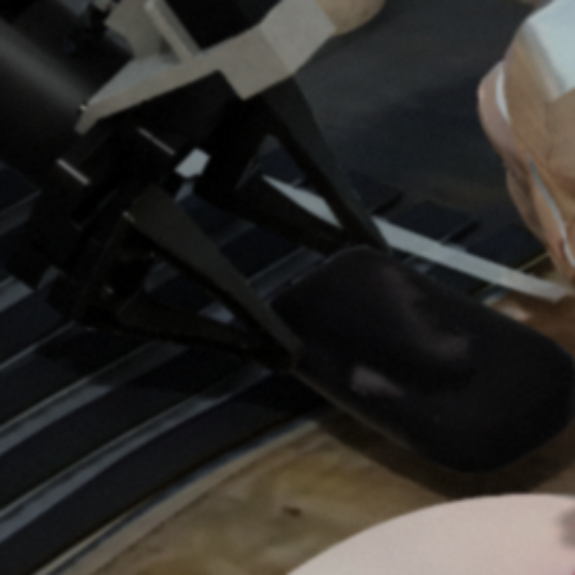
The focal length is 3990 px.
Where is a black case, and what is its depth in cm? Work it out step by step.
Pixel: (478, 395)
Edge pixels: (277, 291), (558, 434)
Span in pixels = sqrt((558 - 277)^2 + (434 - 291)^2) = 315 px
Real span: about 11.3 cm
Depth = focal length * real span / span in pixels = 3990 * 11.3 / 315 = 143.1 cm
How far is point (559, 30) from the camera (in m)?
1.27
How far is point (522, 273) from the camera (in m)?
1.46
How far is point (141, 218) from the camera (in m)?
1.31
